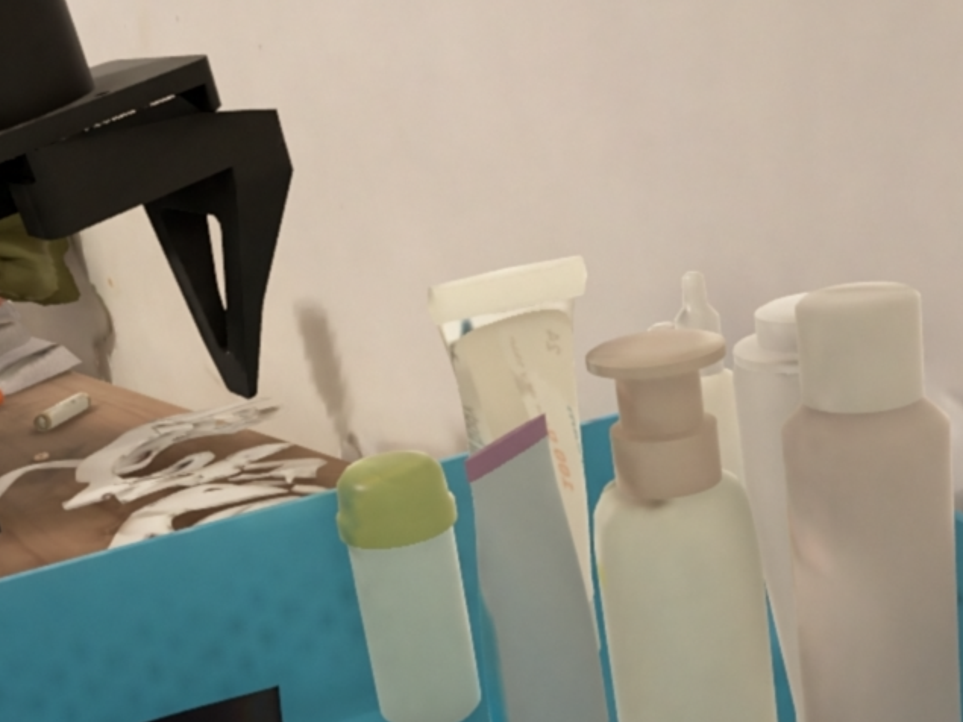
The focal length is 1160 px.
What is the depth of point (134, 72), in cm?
30.2
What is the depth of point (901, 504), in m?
0.257
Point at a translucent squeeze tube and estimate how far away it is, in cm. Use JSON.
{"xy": [540, 619], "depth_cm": 31.0}
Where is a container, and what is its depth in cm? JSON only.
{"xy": [388, 492], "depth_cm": 35.8}
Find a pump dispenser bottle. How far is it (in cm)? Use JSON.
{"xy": [707, 660], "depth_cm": 31.4}
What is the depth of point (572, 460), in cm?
39.2
